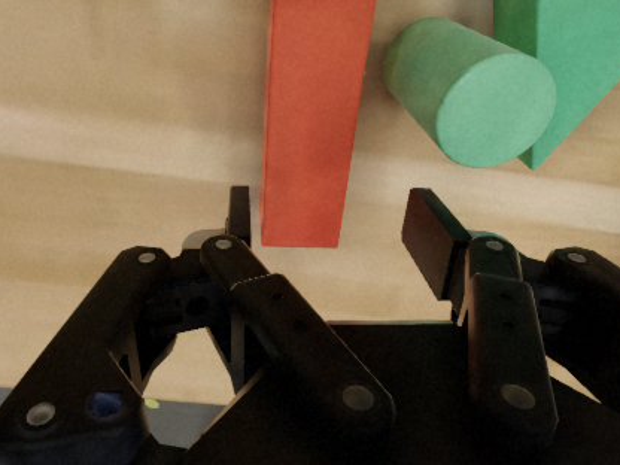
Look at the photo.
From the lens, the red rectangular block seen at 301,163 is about 0.201 metres away.
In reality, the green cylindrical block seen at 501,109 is 0.042 metres wide.
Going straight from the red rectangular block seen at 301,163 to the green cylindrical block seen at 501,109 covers 0.077 metres.
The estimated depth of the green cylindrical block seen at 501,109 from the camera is 0.154 metres.
